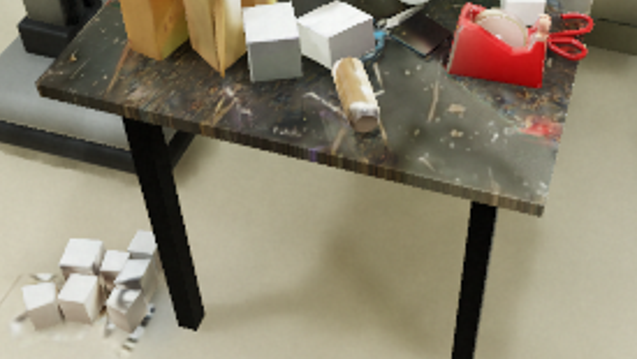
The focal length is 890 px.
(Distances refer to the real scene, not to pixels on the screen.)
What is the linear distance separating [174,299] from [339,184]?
50.2 centimetres

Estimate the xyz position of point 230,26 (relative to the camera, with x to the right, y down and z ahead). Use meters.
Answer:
(-0.125, -0.225, 1.334)

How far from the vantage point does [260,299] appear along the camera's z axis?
6.449 ft

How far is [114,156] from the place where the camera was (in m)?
2.13

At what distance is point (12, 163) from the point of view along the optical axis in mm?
2257

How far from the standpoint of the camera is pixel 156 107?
4.355 ft

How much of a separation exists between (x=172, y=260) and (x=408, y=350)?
1.668 feet

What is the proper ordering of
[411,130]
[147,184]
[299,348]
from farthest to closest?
1. [299,348]
2. [147,184]
3. [411,130]

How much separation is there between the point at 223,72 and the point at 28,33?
100.4 centimetres

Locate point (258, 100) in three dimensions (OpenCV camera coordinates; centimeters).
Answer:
(-8.4, -11.6, 132.9)

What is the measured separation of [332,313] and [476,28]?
847 mm

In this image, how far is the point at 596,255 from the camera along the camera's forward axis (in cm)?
198.6

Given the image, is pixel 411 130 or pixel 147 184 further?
pixel 147 184

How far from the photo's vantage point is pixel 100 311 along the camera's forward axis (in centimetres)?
197.2

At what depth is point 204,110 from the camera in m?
1.32

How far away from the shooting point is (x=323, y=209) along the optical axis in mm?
2118
